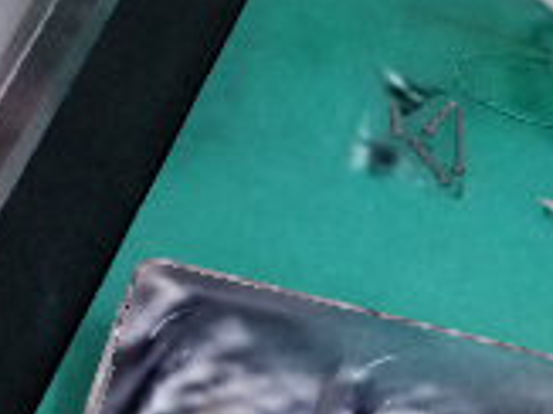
Is the distance from the camera to point 459,59 greater than the distance to point 395,347?
Yes
How far away from the viewer does point 307,330 sit?
1136 millimeters
Please report the distance between the lens and point 385,402.
1132 millimeters
